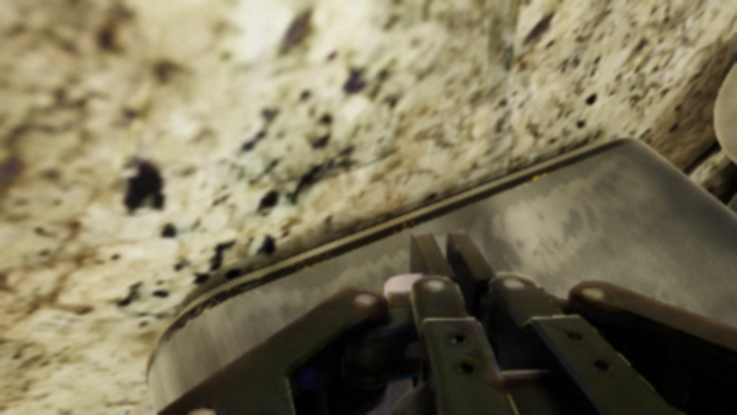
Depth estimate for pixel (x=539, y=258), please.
18.5 cm
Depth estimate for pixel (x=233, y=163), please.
15.4 cm
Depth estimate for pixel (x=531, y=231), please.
19.3 cm
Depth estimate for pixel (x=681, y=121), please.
29.7 cm
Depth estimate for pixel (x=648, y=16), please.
20.6 cm
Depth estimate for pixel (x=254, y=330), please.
16.1 cm
